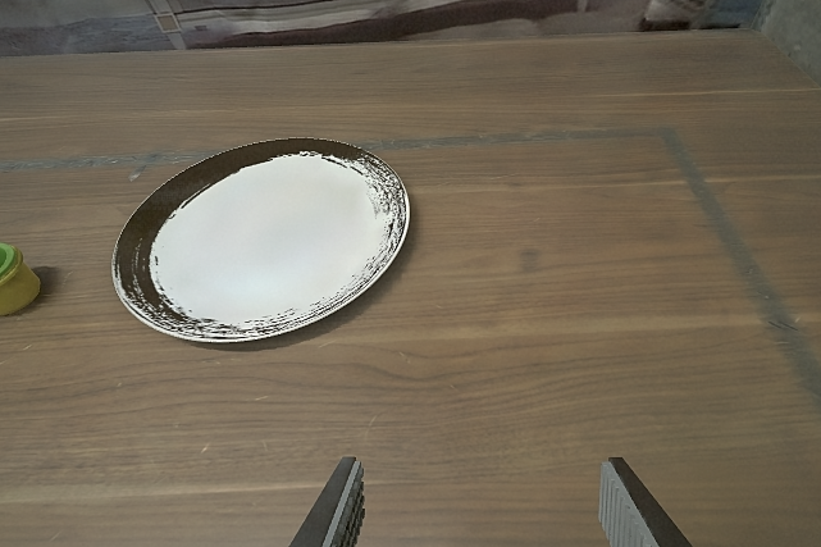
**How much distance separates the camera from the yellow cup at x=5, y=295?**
0.380m

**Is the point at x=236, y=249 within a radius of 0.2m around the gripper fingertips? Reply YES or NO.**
NO

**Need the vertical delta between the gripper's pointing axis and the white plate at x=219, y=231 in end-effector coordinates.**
0.068m up

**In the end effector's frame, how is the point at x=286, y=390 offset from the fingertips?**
0.133m left, 0.039m down, 0.163m forward

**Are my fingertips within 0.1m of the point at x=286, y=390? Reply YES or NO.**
NO

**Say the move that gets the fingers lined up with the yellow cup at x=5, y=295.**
0.371m left, 0.022m up

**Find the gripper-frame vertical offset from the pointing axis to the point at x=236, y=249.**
0.053m up

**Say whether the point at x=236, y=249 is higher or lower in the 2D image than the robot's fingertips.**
higher

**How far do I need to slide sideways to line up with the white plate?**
0.234m left

